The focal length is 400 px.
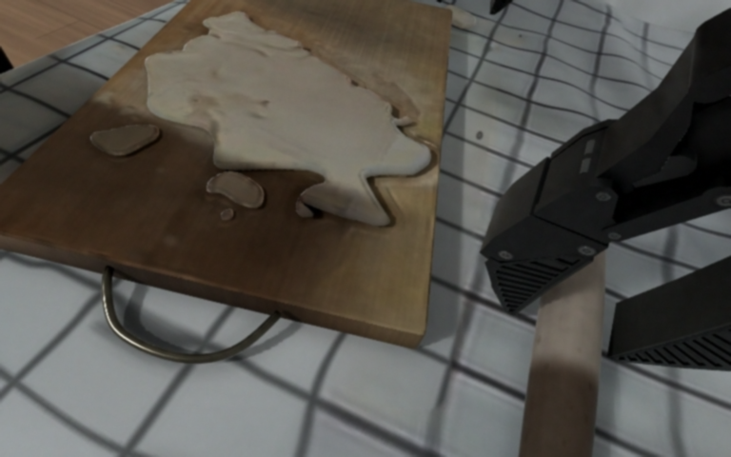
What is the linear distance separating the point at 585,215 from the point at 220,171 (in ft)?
0.528

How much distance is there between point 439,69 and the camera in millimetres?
283

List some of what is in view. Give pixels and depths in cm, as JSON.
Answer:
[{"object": "dough scrap", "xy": [231, 183], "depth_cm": 19.0}, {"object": "white dough sheet", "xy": [208, 83], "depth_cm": 23.0}]

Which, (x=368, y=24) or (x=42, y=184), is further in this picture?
(x=368, y=24)

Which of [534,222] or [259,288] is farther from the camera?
[259,288]

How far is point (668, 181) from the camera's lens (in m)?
0.095

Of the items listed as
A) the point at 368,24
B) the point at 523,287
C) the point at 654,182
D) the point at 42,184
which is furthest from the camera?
the point at 368,24

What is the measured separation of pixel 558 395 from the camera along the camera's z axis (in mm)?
144

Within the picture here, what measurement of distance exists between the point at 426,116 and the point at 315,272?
0.433 feet

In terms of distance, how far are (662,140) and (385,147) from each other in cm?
14.3

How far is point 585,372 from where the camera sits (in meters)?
0.149

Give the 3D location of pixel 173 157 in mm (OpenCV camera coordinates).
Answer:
(-96, -35, 199)

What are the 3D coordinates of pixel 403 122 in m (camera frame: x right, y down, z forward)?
(0.022, -0.063, 0.235)

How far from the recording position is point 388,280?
17.3cm

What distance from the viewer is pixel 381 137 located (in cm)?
21.9

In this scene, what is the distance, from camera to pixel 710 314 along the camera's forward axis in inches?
5.06

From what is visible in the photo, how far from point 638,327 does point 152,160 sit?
231mm

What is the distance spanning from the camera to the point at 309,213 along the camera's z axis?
0.183 m
